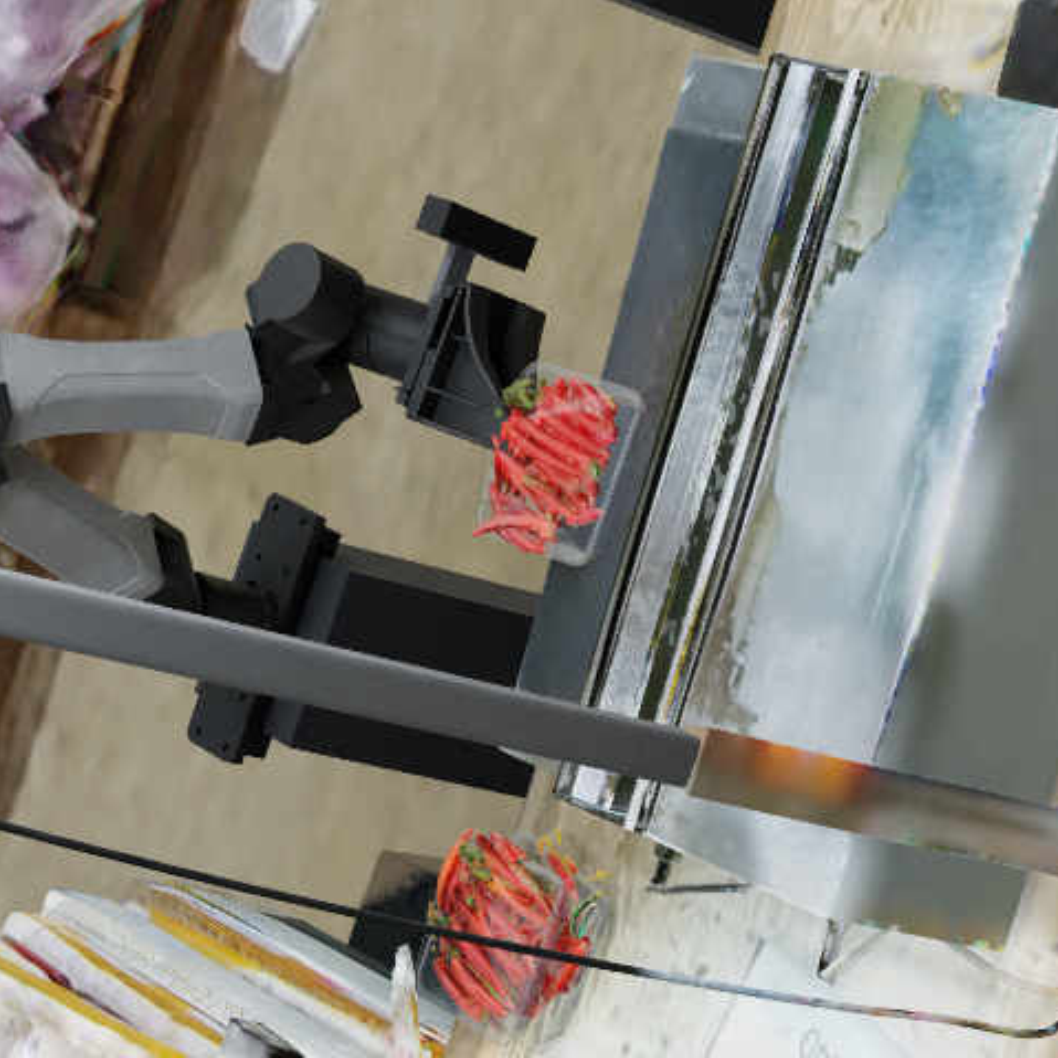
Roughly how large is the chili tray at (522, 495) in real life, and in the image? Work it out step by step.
True size ≈ 12.3 cm
Edge pixels: (528, 552), (584, 373)
Size in pixels = √((584 - 528)² + (552 - 373)²) = 188 px
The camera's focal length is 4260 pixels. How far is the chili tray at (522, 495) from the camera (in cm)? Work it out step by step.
Distance from the camera = focal length · true size / size in pixels = 4260 · 12.3 / 188 = 278.7 cm
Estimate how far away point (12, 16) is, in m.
4.559
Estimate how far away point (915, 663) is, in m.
2.472
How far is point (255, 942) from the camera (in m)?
3.185
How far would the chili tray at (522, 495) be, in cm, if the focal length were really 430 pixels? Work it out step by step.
Distance from the camera = focal length · true size / size in pixels = 430 · 12.3 / 188 = 28.1 cm
